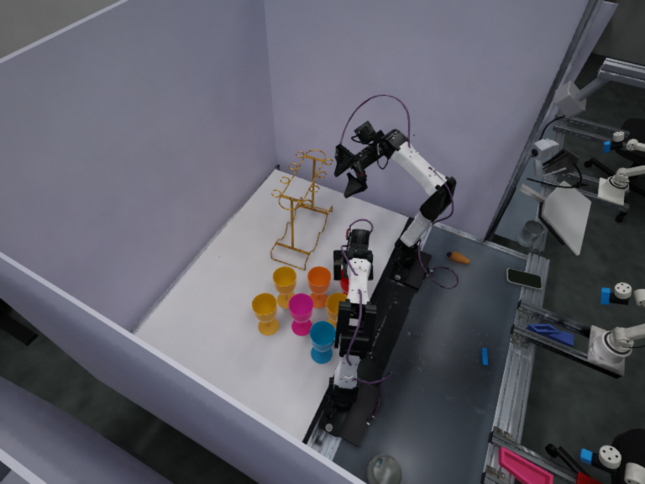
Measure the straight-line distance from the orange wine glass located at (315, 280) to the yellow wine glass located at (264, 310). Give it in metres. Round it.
I get 0.2 m.
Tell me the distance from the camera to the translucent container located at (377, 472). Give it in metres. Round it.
Estimated at 1.1 m.
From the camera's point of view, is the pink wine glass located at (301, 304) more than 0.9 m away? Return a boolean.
true
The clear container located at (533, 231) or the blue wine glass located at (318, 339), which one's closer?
The blue wine glass is nearer.
